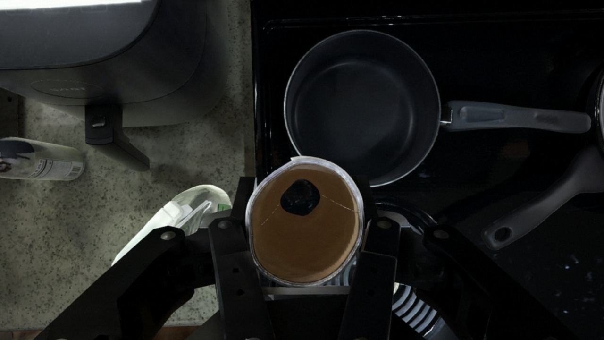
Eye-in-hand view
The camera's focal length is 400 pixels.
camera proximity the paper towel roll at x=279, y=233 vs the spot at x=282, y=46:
the paper towel roll at x=279, y=233
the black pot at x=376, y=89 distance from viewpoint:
56.9 centimetres
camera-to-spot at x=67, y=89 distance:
41.4 centimetres
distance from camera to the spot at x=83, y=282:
62.0 centimetres
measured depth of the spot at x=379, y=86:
57.0 centimetres
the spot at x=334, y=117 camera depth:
56.7 centimetres
